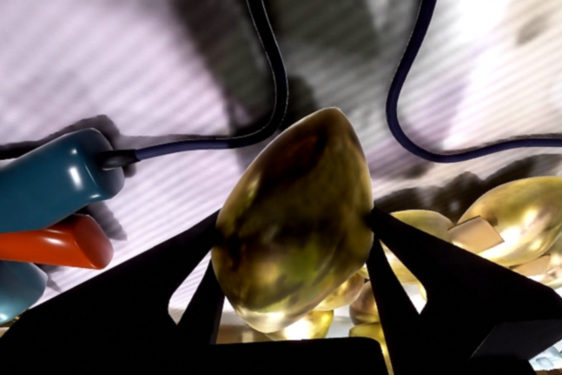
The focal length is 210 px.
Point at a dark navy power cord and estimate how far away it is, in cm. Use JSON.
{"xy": [399, 135], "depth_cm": 11.9}
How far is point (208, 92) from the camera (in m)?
0.102
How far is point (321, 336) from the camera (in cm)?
19.7
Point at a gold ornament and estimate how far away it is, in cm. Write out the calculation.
Location: (307, 206)
Edges: (220, 286), (367, 161)
Span in the image = √((367 − 220)² + (286 − 161)²) = 193 px
Physical span ≈ 8.0 cm
Depth = focal length × physical span / span in the image = 210 × 8.0 / 193 = 8.7 cm
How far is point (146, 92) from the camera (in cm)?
10.0
